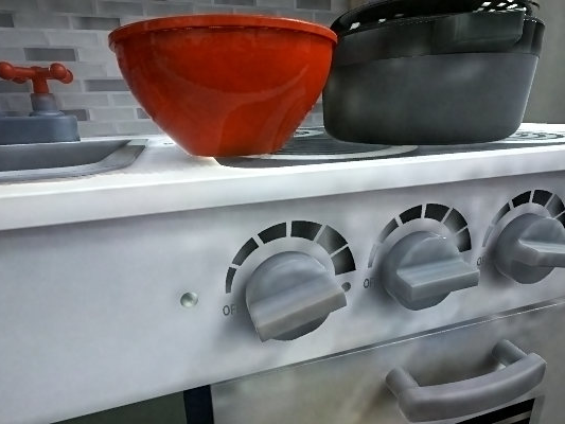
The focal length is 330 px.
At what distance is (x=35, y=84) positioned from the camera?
268 mm

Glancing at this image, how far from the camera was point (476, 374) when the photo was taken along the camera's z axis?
0.729 ft

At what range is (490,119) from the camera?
0.167 metres

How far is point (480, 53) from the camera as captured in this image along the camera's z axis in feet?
0.508

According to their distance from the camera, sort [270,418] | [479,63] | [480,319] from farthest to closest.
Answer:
[480,319] → [270,418] → [479,63]

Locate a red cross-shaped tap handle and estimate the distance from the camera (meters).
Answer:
[62,73], 0.259 meters

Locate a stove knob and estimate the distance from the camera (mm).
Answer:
(526, 262), 170 mm

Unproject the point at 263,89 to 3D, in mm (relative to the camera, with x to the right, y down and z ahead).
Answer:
(-8, -49, 133)

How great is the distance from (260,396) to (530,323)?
184 millimetres

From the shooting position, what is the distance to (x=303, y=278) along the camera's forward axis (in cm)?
14.2

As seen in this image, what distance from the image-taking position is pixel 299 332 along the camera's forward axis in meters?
0.149

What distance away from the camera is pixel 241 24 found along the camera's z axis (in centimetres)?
11.8

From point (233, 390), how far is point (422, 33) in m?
0.195

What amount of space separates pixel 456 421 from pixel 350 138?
205 mm

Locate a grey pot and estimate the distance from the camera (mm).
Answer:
(479,102), 163 mm

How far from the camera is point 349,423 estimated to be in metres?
0.200

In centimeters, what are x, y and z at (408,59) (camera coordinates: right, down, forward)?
(6.0, -7.3, 16.0)

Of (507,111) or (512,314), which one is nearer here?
(507,111)

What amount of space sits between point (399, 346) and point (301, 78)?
156 millimetres

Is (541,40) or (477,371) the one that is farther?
(477,371)

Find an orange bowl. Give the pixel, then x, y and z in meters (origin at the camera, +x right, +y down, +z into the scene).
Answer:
(275, 66), at (-0.003, -0.057, 0.130)
